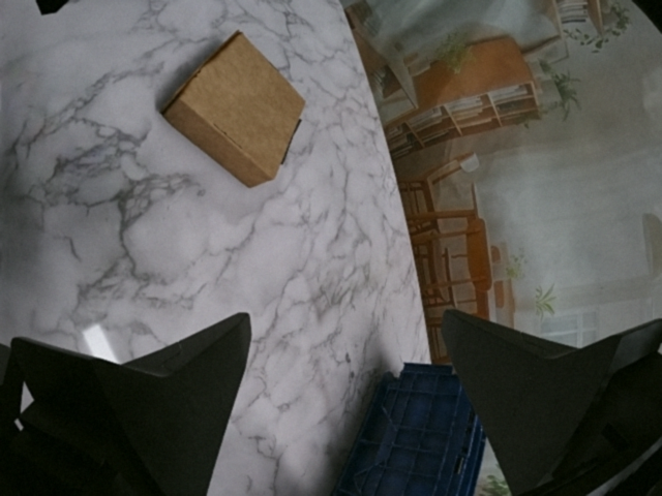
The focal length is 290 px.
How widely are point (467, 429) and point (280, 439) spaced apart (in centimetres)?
20.2

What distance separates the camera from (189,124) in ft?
0.604

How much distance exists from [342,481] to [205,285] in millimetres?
276

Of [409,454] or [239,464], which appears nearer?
[239,464]

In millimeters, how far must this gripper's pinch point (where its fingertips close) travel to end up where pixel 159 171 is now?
169

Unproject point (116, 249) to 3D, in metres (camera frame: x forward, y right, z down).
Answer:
(0.150, -0.134, 0.001)

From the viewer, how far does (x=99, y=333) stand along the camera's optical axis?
13.3 centimetres

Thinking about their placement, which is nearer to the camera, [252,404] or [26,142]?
[26,142]

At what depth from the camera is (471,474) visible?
32.4 cm

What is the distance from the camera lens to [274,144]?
233 mm

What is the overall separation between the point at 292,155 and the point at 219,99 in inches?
4.70

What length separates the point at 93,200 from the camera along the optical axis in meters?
0.139

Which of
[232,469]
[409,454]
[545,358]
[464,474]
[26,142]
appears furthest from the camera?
[464,474]

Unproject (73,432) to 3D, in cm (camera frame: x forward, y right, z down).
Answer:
(3.0, -4.4, 3.2)

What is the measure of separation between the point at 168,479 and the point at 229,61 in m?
0.260

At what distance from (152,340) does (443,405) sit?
303 millimetres

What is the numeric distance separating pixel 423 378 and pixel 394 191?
1.067 ft

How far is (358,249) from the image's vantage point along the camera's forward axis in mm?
385

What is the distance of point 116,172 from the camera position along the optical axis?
0.152 m

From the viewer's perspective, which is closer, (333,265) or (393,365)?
(333,265)

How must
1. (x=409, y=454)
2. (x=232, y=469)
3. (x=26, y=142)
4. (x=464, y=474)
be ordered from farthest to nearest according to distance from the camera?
(x=464, y=474), (x=409, y=454), (x=232, y=469), (x=26, y=142)

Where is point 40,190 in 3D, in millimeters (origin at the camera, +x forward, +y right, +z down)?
(109, -168, -33)

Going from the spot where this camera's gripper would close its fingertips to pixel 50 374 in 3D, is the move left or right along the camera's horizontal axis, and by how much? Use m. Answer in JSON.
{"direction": "left", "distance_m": 0.056}

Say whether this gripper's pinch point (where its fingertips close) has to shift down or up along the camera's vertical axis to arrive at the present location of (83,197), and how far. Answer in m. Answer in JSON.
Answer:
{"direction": "up", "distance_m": 0.060}

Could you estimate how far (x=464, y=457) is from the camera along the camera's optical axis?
231 millimetres

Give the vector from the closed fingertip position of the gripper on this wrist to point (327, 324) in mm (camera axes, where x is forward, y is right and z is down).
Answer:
(204, -11, 54)

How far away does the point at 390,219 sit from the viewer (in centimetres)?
48.5
